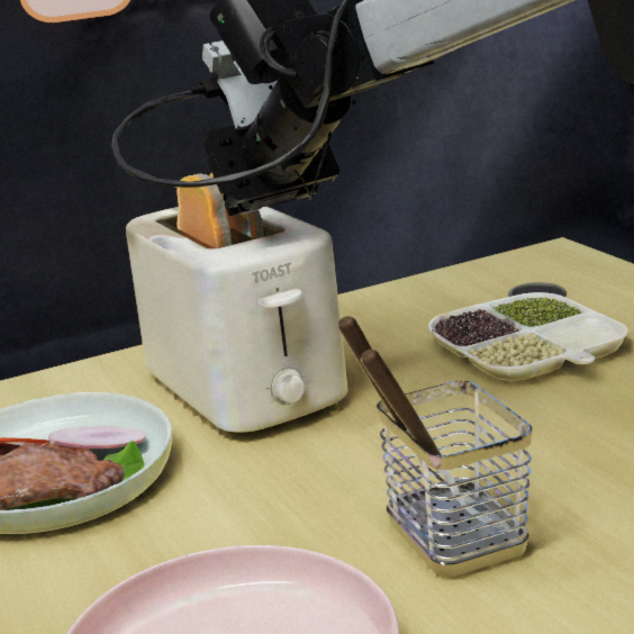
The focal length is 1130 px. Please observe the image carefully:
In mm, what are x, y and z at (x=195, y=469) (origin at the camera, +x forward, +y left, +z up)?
(946, 103, -129)

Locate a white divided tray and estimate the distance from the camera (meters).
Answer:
(487,329), 1.136 meters

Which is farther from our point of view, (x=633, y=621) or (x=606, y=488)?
(x=606, y=488)

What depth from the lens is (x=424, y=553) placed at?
0.778m

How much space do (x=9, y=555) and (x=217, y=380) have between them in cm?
22.9

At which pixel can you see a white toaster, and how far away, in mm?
[279, 347], 968 mm

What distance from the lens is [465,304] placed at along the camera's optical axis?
4.083ft

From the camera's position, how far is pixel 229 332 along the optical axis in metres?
0.948

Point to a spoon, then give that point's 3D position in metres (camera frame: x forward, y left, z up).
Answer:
[395,394], at (0.727, -0.050, -0.050)

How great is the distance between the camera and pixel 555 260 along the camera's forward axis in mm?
1351

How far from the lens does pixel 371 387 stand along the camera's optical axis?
3.498 ft

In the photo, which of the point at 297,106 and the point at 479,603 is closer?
the point at 479,603

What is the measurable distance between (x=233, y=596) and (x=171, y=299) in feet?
1.071

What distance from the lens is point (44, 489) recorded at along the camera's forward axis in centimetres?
88.5

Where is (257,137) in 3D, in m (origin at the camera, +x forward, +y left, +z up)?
(0.894, 0.047, 0.142)

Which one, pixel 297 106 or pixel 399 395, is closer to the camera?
pixel 399 395

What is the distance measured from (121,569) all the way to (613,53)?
1.598 feet

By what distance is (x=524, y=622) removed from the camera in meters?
0.718

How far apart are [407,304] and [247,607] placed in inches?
22.42

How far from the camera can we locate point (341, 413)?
1021 mm

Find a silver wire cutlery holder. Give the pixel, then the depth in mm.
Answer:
(453,539), 798 mm
